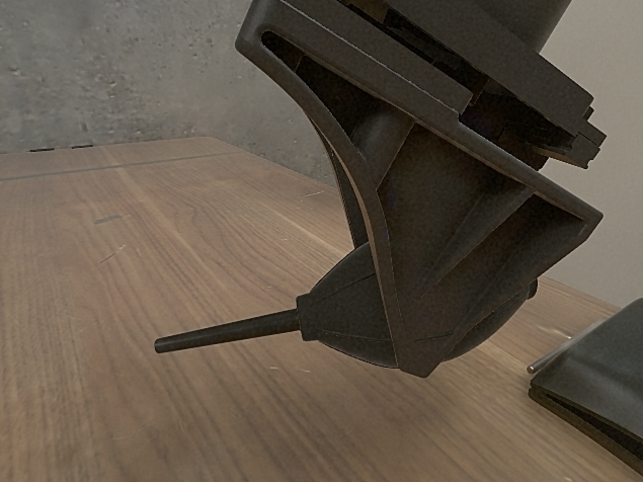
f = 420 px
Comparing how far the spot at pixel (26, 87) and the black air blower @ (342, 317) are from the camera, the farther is the spot at pixel (26, 87).
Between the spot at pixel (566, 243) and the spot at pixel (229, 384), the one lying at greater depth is the spot at pixel (229, 384).
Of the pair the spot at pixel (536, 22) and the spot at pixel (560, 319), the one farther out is the spot at pixel (560, 319).
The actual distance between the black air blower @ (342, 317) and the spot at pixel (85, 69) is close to 91cm.
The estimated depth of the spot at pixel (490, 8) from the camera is 10cm.
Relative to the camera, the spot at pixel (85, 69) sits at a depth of 85cm.
